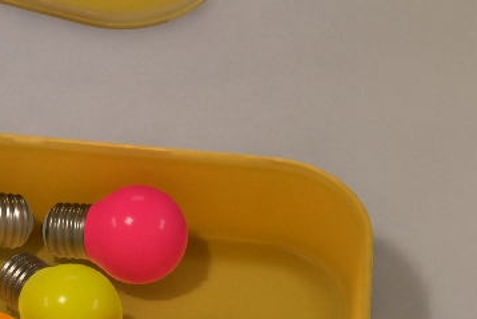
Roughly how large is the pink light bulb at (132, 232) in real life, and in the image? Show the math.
Physical span ≈ 6.3 cm
Opposite edges: (57, 203), (185, 252)
Apparent span = √((185 - 57)² + (252 - 203)²) = 137 px
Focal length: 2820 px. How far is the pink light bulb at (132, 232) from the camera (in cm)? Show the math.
Distance from the camera = focal length × physical span / apparent span = 2820 × 6.3 / 137 = 129.7 cm
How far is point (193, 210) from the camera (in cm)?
125.6
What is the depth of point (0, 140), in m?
1.237
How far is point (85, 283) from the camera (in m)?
1.193
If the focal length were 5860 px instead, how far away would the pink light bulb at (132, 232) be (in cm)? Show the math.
Distance from the camera = focal length × physical span / apparent span = 5860 × 6.3 / 137 = 269.5 cm
